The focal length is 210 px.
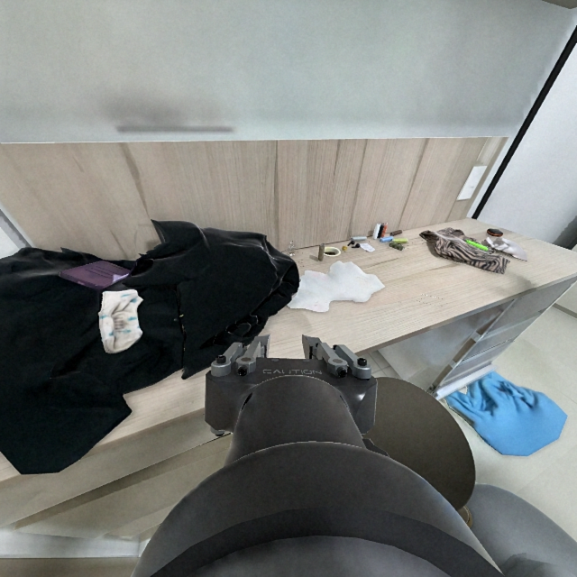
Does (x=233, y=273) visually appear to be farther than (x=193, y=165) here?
No

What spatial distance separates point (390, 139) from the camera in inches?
26.30

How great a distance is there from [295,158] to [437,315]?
0.566 m

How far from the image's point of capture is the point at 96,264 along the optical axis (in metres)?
0.509

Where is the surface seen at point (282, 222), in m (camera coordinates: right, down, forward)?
(-0.020, -0.222, 0.700)

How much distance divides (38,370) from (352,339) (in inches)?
22.18

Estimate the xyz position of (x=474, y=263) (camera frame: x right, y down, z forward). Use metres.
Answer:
(0.612, -0.082, 0.688)

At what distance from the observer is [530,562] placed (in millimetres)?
492

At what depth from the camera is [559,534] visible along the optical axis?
1.821 feet

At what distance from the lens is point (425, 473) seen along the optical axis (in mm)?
524

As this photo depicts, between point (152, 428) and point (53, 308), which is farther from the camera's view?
point (53, 308)

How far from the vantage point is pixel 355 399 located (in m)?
0.100

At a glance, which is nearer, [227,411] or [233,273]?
[227,411]

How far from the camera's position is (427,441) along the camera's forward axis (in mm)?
578

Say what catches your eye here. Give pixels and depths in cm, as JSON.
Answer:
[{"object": "black garment", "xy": [227, 274], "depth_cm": 47.0}, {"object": "zebra print cloth", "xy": [447, 240], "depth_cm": 76.7}, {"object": "purple rectangular slab", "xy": [98, 275], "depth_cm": 46.9}, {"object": "white sheet", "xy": [348, 287], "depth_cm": 58.9}, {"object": "blue towel", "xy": [482, 407], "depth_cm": 100.4}]

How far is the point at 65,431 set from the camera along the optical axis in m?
0.308

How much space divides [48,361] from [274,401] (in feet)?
1.636

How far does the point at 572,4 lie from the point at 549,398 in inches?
61.75
